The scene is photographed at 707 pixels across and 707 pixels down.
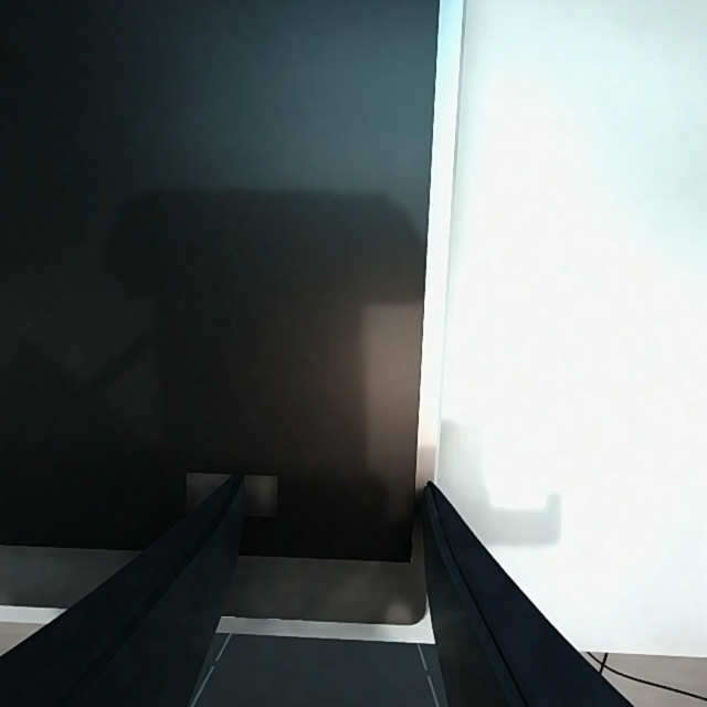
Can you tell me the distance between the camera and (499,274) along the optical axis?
0.12 metres

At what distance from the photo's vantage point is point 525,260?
0.12 meters

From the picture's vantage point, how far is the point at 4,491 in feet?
0.35

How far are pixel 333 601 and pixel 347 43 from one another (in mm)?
147

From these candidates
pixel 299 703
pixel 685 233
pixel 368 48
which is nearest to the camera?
pixel 368 48

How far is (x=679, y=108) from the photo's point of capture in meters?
0.12

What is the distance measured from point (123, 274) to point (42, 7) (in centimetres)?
6.7

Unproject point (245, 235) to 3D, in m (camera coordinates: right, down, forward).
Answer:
(-0.027, -0.030, 0.099)

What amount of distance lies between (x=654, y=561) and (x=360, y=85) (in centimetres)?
17.2

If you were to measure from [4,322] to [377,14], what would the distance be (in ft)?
0.40

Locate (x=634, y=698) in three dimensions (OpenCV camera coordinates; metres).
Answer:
(0.676, 0.830, 0.932)

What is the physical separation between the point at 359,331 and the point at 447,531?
0.05m

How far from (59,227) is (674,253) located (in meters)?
0.18

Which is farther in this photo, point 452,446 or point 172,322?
point 452,446

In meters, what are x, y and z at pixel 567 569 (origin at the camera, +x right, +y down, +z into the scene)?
(0.072, 0.073, 0.131)

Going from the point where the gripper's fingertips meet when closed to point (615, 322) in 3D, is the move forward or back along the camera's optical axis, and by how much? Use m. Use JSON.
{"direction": "forward", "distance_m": 0.018}

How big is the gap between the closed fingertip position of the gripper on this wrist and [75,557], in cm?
7.6

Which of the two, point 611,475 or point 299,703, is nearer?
point 611,475

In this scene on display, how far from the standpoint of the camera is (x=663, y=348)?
12.5 cm

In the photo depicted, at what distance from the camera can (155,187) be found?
0.10 metres

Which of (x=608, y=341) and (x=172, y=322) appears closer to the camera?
(x=172, y=322)

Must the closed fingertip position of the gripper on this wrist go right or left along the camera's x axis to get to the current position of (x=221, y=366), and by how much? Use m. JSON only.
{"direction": "left", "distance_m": 0.030}

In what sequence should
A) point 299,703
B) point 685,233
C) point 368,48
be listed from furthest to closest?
1. point 299,703
2. point 685,233
3. point 368,48

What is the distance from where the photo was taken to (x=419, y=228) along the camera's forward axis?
9.8 cm

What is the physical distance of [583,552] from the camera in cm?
13.1

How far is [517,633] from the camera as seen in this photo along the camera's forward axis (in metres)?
0.06

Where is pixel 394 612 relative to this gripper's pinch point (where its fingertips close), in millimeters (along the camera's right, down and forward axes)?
(17, 34, 5)
